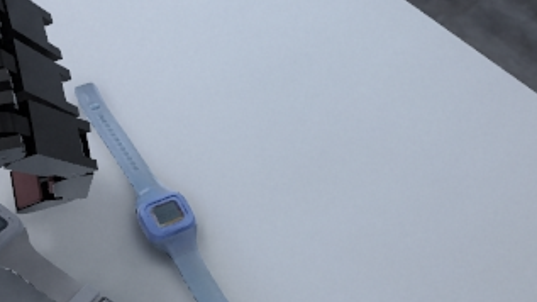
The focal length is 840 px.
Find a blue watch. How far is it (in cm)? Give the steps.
Location: (171, 234)
Edge pixels: (137, 213), (179, 192)
Span in the image = √((179 − 137)² + (213 − 192)²) = 47 px
Actual span ≈ 3.2 cm
Distance = focal length × actual span ÷ span in the image = 840 × 3.2 ÷ 47 = 57.2 cm
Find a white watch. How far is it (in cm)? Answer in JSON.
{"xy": [4, 229], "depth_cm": 49.9}
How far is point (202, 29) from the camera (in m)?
0.684
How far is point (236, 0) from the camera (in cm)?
71.4
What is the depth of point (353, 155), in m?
0.620
